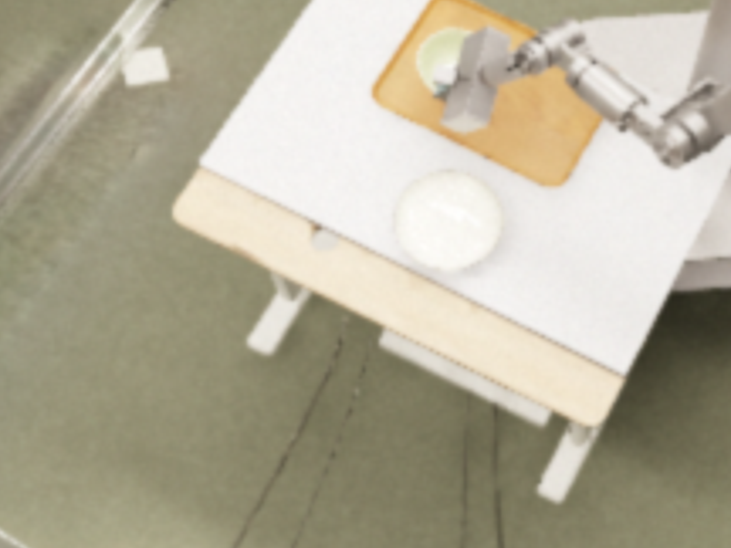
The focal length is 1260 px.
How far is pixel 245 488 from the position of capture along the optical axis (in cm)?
264.5

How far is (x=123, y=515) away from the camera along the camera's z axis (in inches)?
104.32

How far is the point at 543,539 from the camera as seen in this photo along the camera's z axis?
2541 millimetres

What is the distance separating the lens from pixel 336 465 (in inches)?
104.09

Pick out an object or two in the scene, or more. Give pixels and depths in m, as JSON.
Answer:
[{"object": "white plate", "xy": [445, 228], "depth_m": 2.102}]

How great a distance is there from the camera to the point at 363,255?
6.982ft
